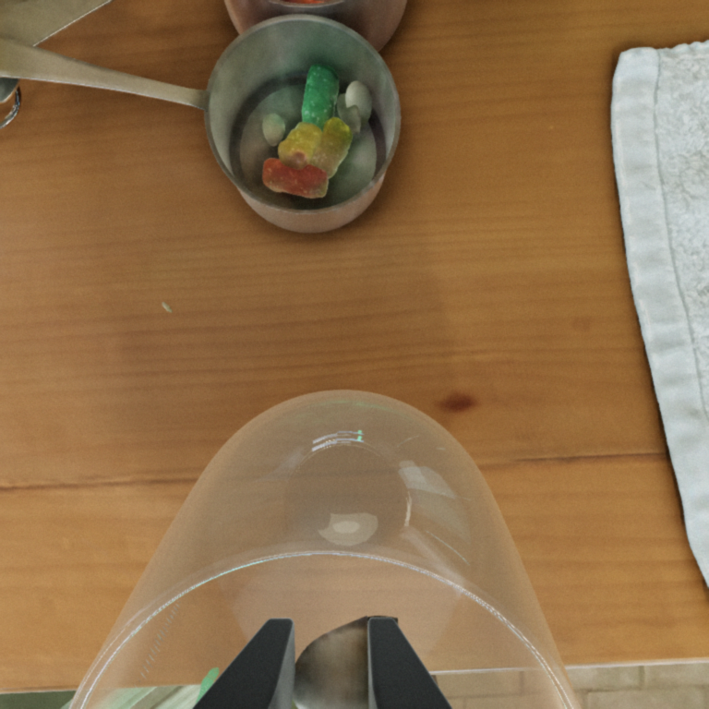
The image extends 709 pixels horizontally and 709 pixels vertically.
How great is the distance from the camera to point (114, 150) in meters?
0.16

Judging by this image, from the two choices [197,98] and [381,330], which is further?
[381,330]

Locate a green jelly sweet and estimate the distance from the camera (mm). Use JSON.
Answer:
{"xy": [320, 90], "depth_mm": 145}

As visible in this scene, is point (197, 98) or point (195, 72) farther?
point (195, 72)

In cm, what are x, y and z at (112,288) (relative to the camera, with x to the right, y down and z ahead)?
(-9.4, -2.6, 15.8)

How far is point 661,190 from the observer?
0.497 feet

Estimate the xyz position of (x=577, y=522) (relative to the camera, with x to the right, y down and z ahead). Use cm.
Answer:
(8.7, 6.6, 15.9)

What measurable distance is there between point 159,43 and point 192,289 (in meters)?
0.10

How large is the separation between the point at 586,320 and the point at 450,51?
116 mm

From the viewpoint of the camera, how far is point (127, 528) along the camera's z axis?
6.30 inches

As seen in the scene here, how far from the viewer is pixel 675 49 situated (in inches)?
6.01

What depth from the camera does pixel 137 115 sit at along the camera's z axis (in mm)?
157

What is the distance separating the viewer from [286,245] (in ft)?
0.52

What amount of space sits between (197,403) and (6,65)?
0.391 feet

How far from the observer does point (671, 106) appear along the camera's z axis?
15.1cm

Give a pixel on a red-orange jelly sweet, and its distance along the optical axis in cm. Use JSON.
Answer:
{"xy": [308, 186], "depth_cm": 14.7}

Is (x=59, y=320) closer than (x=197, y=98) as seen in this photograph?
No

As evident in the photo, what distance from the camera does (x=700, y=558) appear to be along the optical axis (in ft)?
0.51

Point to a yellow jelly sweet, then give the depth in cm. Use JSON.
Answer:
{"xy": [339, 133], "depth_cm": 14.6}

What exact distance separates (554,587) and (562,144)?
172 mm
